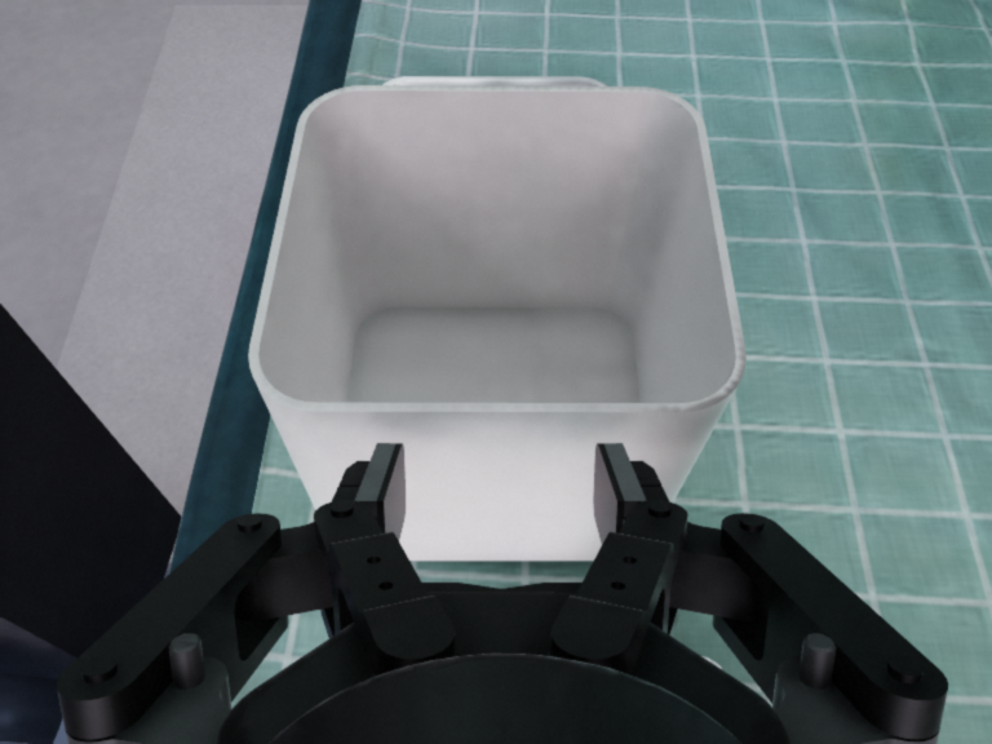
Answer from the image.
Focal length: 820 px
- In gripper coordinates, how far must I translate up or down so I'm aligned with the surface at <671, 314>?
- The gripper should go 1.6 centimeters up.
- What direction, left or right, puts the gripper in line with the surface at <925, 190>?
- Right, I think.
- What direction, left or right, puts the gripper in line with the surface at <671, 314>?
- Right, I think.
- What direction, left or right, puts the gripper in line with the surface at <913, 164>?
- Right, I think.
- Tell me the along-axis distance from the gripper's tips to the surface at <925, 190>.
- Close to 27.3 centimeters.
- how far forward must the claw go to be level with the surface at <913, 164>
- It's 28.8 centimeters.
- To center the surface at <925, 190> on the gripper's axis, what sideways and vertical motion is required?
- Shift 24.2 centimeters right and 5.1 centimeters up.
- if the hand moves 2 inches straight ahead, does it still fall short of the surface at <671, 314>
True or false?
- true
